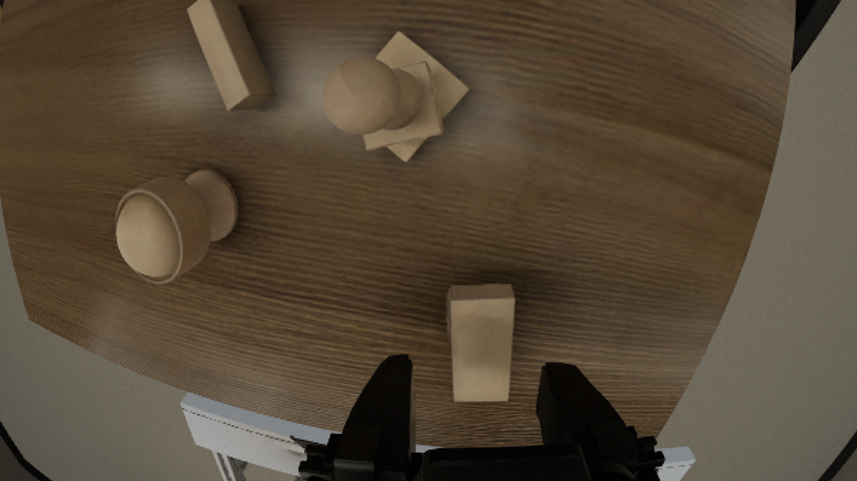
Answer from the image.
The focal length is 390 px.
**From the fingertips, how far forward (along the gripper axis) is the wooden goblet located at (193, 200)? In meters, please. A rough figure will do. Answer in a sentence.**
The axial distance from the jaws to the wooden goblet located at (193, 200) is 0.04 meters.

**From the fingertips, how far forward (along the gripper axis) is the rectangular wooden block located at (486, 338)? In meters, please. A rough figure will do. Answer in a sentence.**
The axial distance from the jaws to the rectangular wooden block located at (486, 338) is 0.04 meters.

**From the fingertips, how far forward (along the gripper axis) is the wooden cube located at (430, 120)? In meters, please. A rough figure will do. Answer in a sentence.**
The axial distance from the jaws to the wooden cube located at (430, 120) is 0.04 meters.

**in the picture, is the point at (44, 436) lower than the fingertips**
Yes.

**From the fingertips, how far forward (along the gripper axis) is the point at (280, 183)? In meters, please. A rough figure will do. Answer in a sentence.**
The axial distance from the jaws to the point at (280, 183) is 0.08 meters.

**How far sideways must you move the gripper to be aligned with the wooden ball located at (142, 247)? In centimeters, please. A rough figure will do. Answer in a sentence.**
In the left-right direction, the wooden ball located at (142, 247) is displaced from the claw by 14 centimeters left.

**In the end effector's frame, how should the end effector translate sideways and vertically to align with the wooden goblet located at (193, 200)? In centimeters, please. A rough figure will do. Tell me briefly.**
It's 13 centimeters left and 6 centimeters up.

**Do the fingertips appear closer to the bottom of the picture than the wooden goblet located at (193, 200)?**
Yes.

